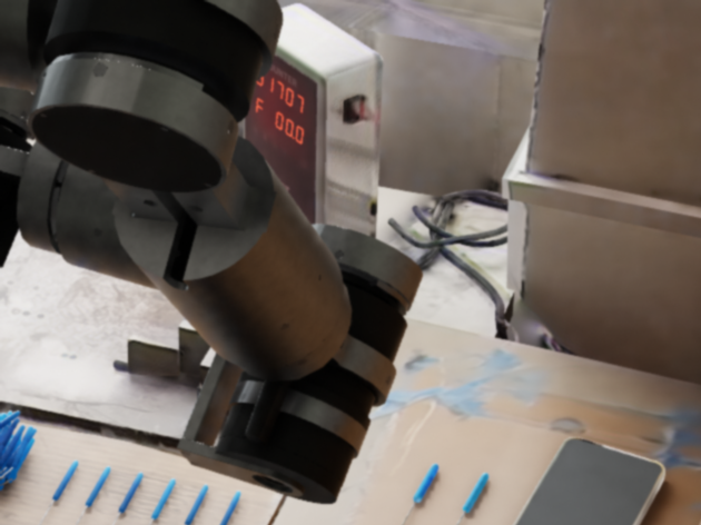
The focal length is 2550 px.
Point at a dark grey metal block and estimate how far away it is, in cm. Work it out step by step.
Pixel: (147, 362)
Edge pixels: (128, 352), (180, 369)
Apparent span = sqrt((180 - 128)^2 + (369 - 352)^2) = 55 px
Real span: about 4.0 cm
Distance = focal length * real span / apparent span = 2550 * 4.0 / 55 = 185.5 cm
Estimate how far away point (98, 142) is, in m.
1.164
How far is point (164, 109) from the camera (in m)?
1.127
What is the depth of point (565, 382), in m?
1.935
